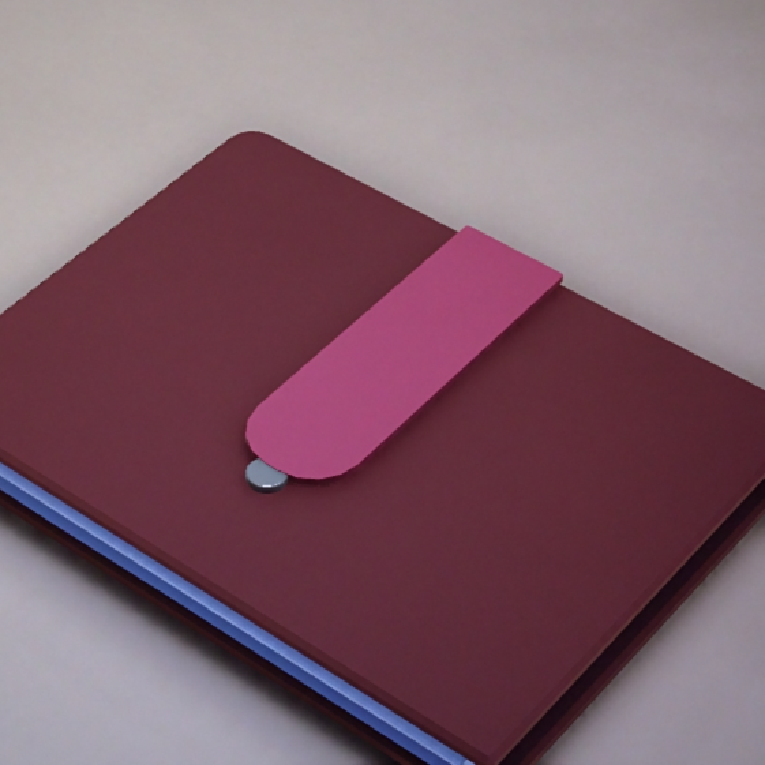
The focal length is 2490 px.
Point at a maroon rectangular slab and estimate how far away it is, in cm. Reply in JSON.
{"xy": [442, 394], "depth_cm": 35.7}
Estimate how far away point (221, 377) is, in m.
0.36
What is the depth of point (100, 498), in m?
0.34
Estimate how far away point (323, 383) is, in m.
0.36
